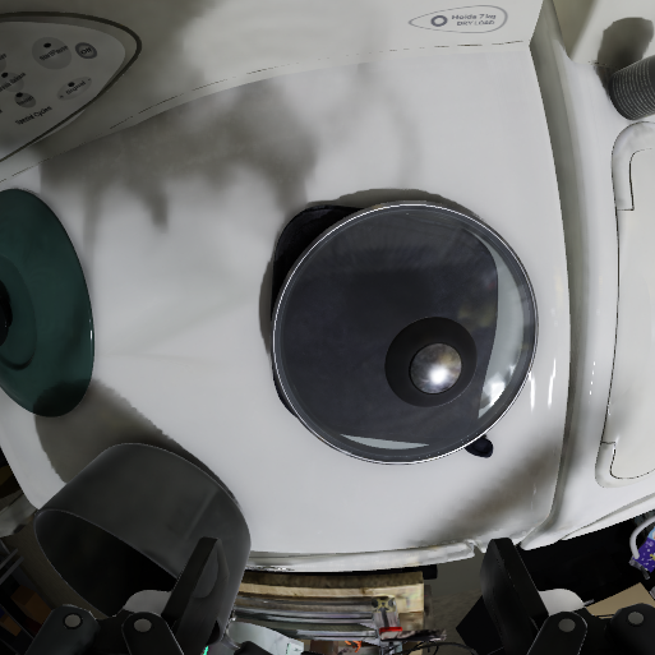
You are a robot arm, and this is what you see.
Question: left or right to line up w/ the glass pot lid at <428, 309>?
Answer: In the photo, the glass pot lid at <428, 309> is found to the right of the gripper.

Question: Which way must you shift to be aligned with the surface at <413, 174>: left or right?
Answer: The surface at <413, 174> lies to the gripper's right.

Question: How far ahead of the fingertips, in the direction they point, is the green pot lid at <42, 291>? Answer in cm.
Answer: The gripper's remaining advance to be level with the green pot lid at <42, 291> is 15.3 cm.

